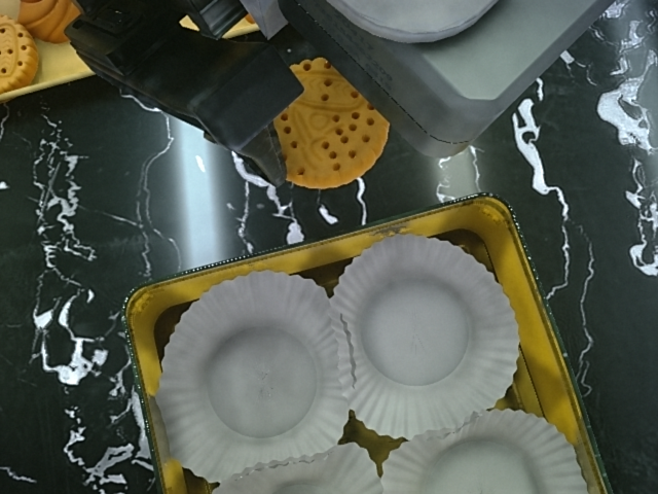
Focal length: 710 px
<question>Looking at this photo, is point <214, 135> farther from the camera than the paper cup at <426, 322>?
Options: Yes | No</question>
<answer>No</answer>
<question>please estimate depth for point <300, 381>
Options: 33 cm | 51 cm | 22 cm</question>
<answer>33 cm</answer>
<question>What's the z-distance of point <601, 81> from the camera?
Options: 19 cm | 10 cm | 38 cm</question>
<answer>38 cm</answer>
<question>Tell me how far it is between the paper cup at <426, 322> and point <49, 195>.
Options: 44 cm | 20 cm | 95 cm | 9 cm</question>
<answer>20 cm</answer>
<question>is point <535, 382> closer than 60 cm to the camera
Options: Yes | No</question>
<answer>Yes</answer>
